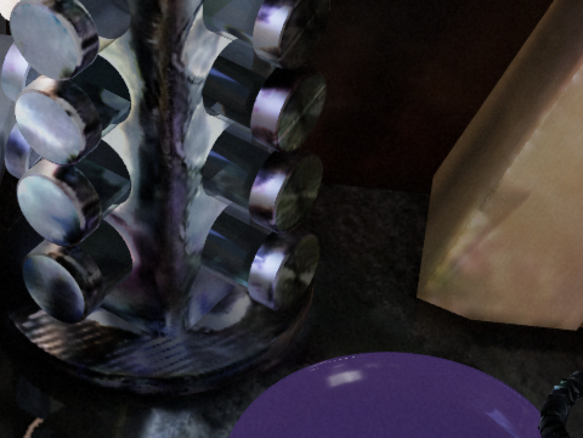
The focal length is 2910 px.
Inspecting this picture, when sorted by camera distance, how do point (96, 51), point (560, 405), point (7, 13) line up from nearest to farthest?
point (560, 405) → point (96, 51) → point (7, 13)

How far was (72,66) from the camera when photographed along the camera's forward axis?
1448 millimetres

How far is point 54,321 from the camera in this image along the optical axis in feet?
5.293

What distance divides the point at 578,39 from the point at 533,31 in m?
0.098

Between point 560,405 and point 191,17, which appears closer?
point 560,405

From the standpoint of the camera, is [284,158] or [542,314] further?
[542,314]

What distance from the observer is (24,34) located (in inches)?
57.36

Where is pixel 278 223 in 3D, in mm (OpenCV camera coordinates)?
(-7, 2, 1535)

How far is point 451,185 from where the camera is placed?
5.475 feet

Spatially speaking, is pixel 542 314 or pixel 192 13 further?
pixel 542 314

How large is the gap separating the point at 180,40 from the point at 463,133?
277 mm

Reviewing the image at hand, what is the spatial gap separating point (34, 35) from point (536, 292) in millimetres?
343

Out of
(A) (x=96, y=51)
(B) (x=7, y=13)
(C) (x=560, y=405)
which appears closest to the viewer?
(C) (x=560, y=405)

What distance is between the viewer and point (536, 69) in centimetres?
159.6

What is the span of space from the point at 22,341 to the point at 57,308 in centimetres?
4.8

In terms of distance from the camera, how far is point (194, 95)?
1.501 metres

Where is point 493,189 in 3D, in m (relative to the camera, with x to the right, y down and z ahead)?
(0.110, -0.016, 1.578)

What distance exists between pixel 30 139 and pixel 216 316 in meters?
0.177

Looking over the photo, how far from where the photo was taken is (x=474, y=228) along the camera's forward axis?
159.8cm

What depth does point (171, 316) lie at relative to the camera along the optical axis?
1.592m

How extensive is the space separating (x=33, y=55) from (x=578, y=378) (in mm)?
373

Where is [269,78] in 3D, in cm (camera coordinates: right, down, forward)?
(-1.2, -7.2, 149.0)

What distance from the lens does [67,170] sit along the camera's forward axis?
1516mm
